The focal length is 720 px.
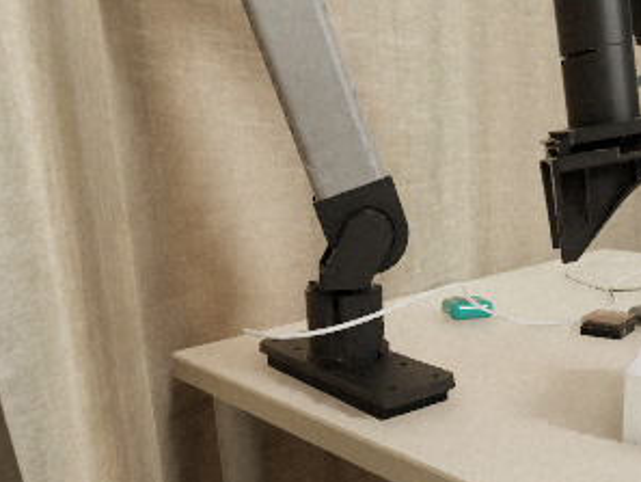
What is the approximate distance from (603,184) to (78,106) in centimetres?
36.4

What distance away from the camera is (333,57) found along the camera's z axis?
536 millimetres

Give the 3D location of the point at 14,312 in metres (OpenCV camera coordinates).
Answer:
(-0.131, 0.033, 0.335)

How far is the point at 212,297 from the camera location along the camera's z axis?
0.755 metres

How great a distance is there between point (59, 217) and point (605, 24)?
15.73 inches

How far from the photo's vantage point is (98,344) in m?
0.398

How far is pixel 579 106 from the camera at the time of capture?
54.7 cm

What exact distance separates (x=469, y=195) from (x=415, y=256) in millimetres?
124

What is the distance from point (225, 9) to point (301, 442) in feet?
1.554

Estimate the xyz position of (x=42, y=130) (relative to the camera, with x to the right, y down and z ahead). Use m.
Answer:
(-0.125, -0.048, 0.360)

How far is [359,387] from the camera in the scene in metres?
0.513

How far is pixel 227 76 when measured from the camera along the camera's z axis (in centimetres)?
75.6

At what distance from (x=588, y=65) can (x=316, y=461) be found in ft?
1.812

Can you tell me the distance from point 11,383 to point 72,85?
0.536 feet

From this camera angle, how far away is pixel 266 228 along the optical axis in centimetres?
79.5

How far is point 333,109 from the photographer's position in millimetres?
540

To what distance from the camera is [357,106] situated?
543 mm

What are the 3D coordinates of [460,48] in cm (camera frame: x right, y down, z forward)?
(18.6, -24.6, 94.3)
